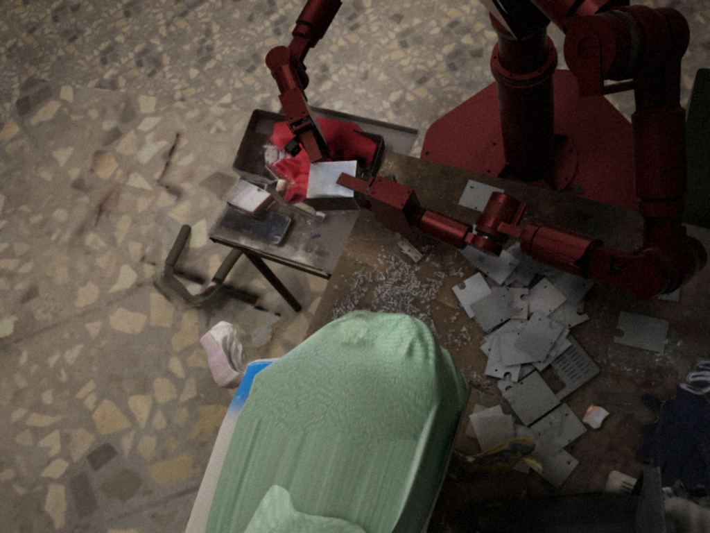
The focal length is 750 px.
The small grey-topped stand at 275,284 is farther from the camera than pixel 240,375 by 0.97 m.
Between pixel 310,363 and the square plate at 533,388, the nearer to the camera turns out to be pixel 310,363.
Between pixel 520,154 and pixel 521,377, the one lying at greater depth is pixel 520,154.
The distance from the camera to pixel 671,196 is 1.08 m.
Looking through the camera, pixel 252,256 is about 1.94 m away.
